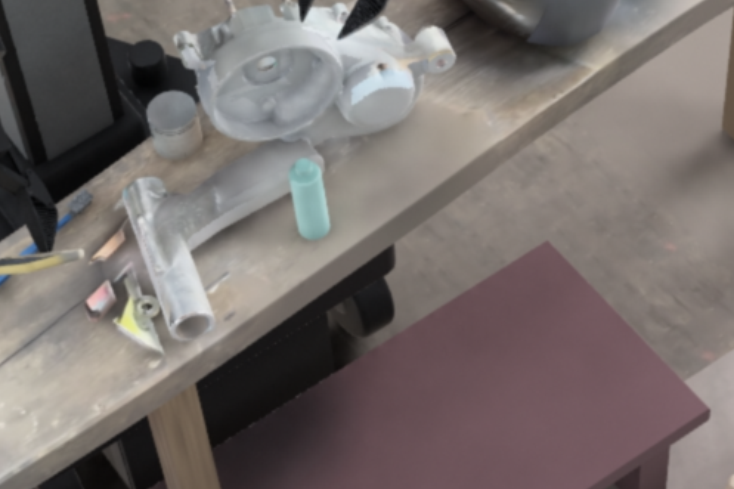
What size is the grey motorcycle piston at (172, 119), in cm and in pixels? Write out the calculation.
True size: about 7.9 cm
Edges: (167, 91), (181, 157)
Size in the image = sqrt((181 - 167)^2 + (157 - 91)^2) = 67 px
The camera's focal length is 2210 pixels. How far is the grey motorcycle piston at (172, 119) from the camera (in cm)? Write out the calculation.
Depth = focal length * true size / size in the image = 2210 * 7.9 / 67 = 260.6 cm
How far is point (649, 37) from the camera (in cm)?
260.8
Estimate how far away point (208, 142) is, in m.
2.603
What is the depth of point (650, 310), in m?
3.168
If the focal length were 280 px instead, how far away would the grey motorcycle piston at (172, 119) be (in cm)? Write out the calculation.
Depth = focal length * true size / size in the image = 280 * 7.9 / 67 = 33.0 cm
